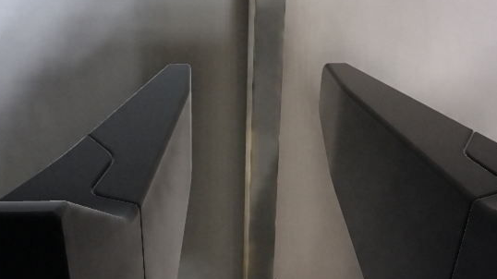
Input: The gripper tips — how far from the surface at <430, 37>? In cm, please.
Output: 4.3 cm.
